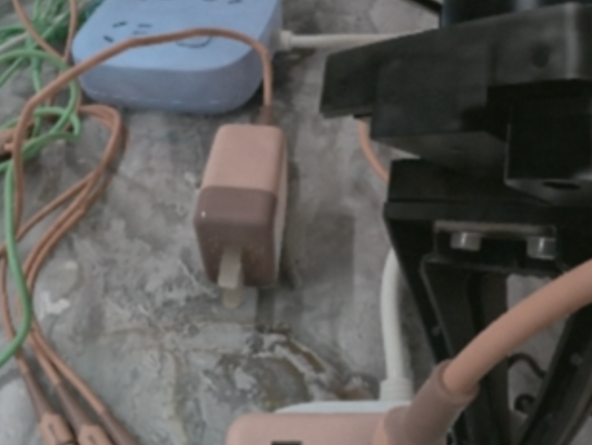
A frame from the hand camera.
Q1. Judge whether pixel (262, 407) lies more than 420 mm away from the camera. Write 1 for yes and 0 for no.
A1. 0

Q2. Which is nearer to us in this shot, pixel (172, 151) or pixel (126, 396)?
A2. Pixel (126, 396)

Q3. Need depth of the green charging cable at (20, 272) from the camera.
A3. Around 171 mm

